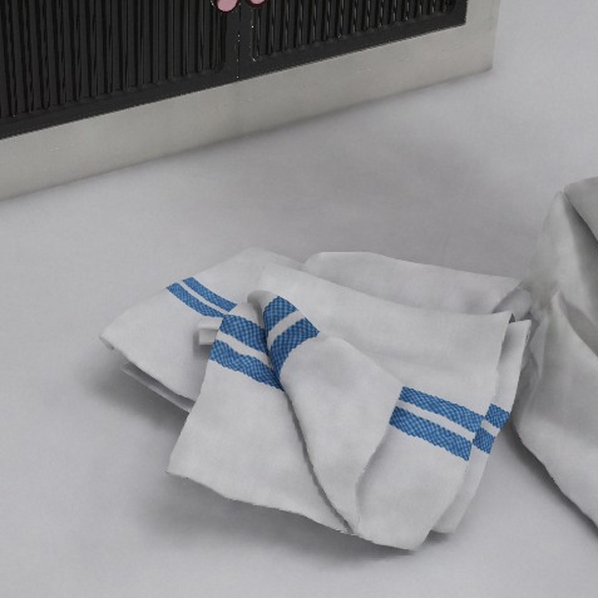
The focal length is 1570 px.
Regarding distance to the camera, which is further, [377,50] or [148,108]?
[377,50]

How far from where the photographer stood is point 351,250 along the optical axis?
1.02 meters

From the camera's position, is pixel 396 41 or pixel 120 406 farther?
pixel 396 41

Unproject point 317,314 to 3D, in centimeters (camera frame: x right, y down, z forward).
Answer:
(1.0, 0.8, 86.3)

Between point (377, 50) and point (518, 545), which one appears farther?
point (377, 50)

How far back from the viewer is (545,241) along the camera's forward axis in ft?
2.96

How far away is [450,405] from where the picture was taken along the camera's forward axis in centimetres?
79.1

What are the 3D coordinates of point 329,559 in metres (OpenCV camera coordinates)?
(0.015, 0.132, 0.793)

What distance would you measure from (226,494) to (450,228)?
34.5cm

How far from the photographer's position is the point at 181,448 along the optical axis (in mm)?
762

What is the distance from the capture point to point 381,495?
0.77m

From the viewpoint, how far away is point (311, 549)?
798mm

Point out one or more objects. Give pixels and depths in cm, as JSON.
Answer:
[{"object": "white towel", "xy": [312, 372], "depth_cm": 78.5}]

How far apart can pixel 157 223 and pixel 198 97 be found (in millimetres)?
108

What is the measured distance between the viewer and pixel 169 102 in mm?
1075

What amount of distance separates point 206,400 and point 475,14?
51.7 cm

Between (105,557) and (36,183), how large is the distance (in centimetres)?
34.5

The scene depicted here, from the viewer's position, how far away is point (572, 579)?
79.1 cm
